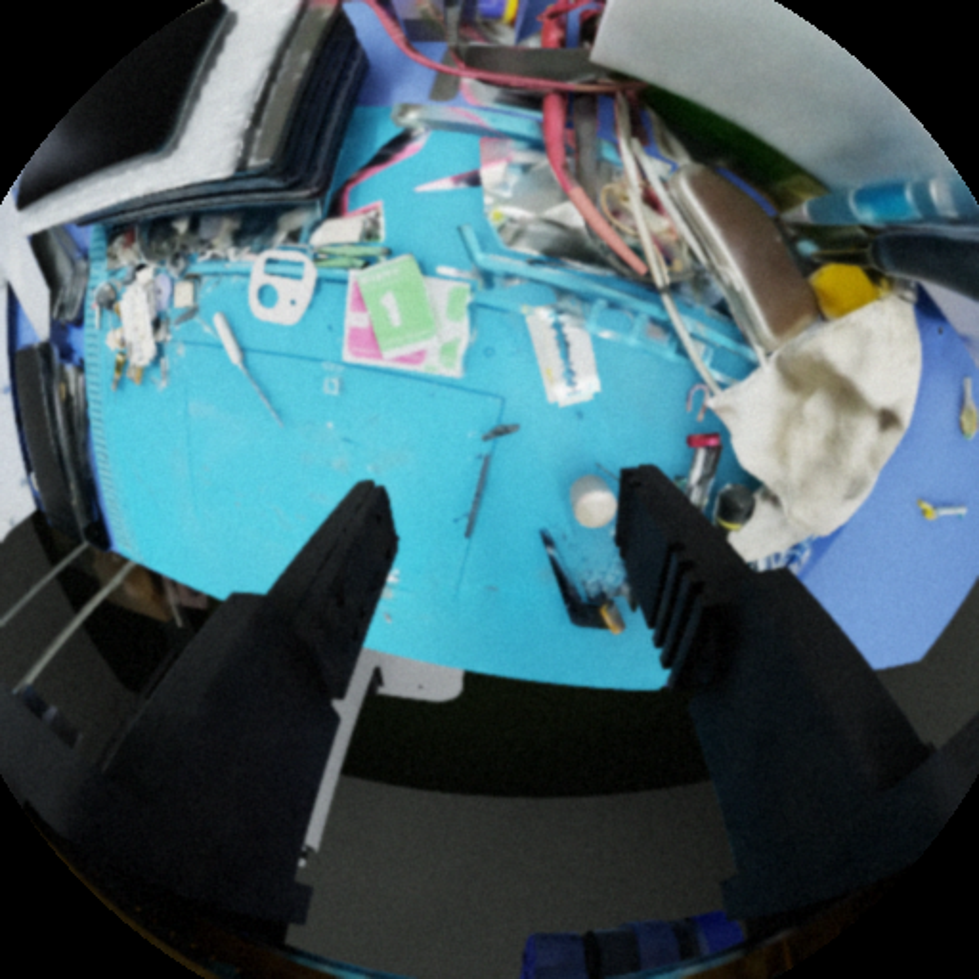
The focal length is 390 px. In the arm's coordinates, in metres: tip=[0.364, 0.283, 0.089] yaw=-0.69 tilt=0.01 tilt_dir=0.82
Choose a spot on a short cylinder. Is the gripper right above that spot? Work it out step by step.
Short cylinder: pixel (589, 488)
Where the gripper would land: (505, 399)
Gap right in the image ~ 0.032 m
Gap up in the image ~ -0.036 m
Image right, in the arm's axes = (cos(yaw), sin(yaw)) = (cos(-0.69), sin(-0.69)) = (0.771, -0.637)
Image up, in the arm's axes = (-sin(yaw), cos(yaw)) = (0.637, 0.771)
Move = gap right * image right + gap up * image up = 0.032 * (0.771, -0.637) + (-0.036) * (0.637, 0.771) = (0.002, -0.048) m
Target = tip + move = (0.364, 0.283) + (0.002, -0.048) = (0.366, 0.235) m
Distance to move = sqrt(0.002**2 + (-0.048)**2) = 0.048 m
Lined up (within 0.02 m)? 0.048 >= 0.02, so no
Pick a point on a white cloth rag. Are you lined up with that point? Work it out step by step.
White cloth rag: pixel (832, 419)
Where the gripper would land: (505, 399)
Gap right in the image ~ 0.131 m
Gap up in the image ~ 0.000 m
Image right, in the arm's axes = (cos(yaw), sin(yaw)) = (cos(-0.69), sin(-0.69)) = (0.771, -0.637)
Image up, in the arm's axes = (-sin(yaw), cos(yaw)) = (0.637, 0.771)
Move = gap right * image right + gap up * image up = 0.131 * (0.771, -0.637) + 0.000 * (0.637, 0.771) = (0.101, -0.083) m
Target = tip + move = (0.364, 0.283) + (0.101, -0.083) = (0.465, 0.200) m
Distance to move = sqrt(0.101**2 + (-0.083)**2) = 0.131 m
Lined up (within 0.02 m)? 0.131 >= 0.02, so no
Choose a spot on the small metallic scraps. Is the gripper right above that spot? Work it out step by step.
Small metallic scraps: pixel (184, 226)
Where the gripper would land: (505, 399)
Gap right in the image ~ -0.138 m
Gap up in the image ~ 0.108 m
Image right, in the arm's axes = (cos(yaw), sin(yaw)) = (cos(-0.69), sin(-0.69)) = (0.771, -0.637)
Image up, in the arm's axes = (-sin(yaw), cos(yaw)) = (0.637, 0.771)
Move = gap right * image right + gap up * image up = -0.138 * (0.771, -0.637) + 0.108 * (0.637, 0.771) = (-0.038, 0.171) m
Target = tip + move = (0.364, 0.283) + (-0.038, 0.171) = (0.326, 0.454) m
Distance to move = sqrt((-0.038)**2 + 0.171**2) = 0.175 m
Lined up (within 0.02 m)? 0.175 >= 0.02, so no
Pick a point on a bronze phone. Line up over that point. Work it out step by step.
Bronze phone: pixel (777, 322)
Where the gripper would land: (505, 399)
Gap right in the image ~ 0.107 m
Gap up in the image ~ 0.035 m
Image right, in the arm's axes = (cos(yaw), sin(yaw)) = (cos(-0.69), sin(-0.69)) = (0.771, -0.637)
Image up, in the arm's axes = (-sin(yaw), cos(yaw)) = (0.637, 0.771)
Move = gap right * image right + gap up * image up = 0.107 * (0.771, -0.637) + 0.035 * (0.637, 0.771) = (0.105, -0.041) m
Target = tip + move = (0.364, 0.283) + (0.105, -0.041) = (0.469, 0.242) m
Distance to move = sqrt(0.105**2 + (-0.041)**2) = 0.113 m
Lined up before moving (within 0.02 m)? 0.113 >= 0.02, so no
